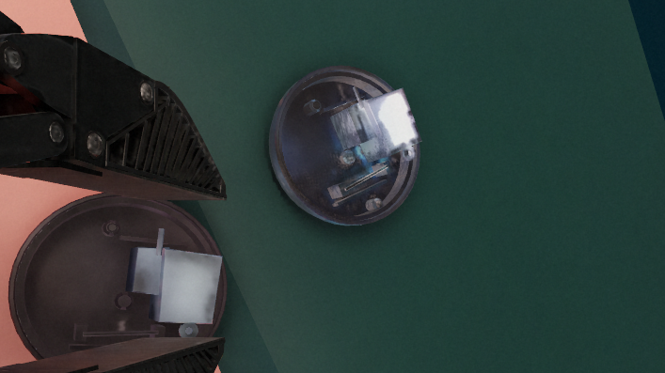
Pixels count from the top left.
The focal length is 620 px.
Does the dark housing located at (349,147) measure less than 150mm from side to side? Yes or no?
yes

